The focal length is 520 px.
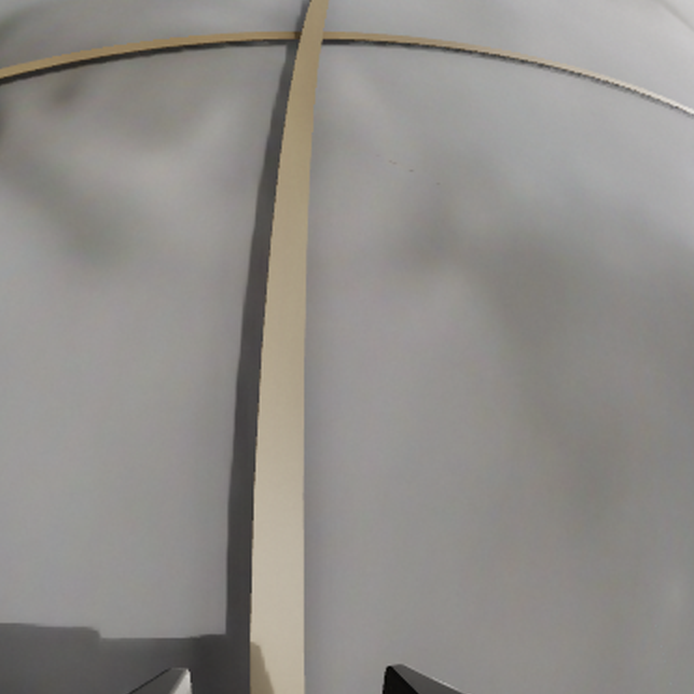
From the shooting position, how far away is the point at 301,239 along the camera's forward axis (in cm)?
13.7

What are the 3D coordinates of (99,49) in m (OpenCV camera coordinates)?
(-0.090, -0.113, 0.159)

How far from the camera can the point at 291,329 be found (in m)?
0.124

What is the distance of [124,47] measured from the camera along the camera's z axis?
163mm

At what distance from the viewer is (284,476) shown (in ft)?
0.353

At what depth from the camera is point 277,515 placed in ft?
0.339

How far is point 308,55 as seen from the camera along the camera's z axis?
0.180 meters

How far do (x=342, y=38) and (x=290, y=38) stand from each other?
0.083 ft

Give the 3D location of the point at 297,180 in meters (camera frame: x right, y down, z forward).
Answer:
(-0.014, -0.048, 0.146)

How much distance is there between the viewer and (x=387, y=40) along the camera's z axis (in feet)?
0.702

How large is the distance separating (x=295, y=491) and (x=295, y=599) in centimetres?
2.3

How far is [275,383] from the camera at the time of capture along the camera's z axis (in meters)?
0.116

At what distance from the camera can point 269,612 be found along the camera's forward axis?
0.094 meters

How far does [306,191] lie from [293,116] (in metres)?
0.033

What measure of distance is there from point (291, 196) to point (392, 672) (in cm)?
12.0

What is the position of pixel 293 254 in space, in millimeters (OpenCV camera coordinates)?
(-14, -24, 134)
